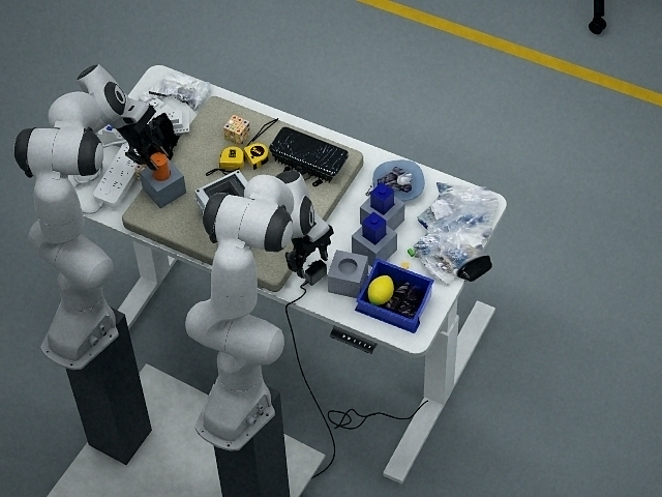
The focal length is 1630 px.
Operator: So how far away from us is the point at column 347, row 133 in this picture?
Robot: about 5.77m
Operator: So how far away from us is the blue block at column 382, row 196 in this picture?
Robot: about 4.52m
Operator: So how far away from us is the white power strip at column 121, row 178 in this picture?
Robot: about 4.72m
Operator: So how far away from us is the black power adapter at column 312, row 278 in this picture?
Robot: about 4.50m
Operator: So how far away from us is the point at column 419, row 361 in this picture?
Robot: about 5.22m
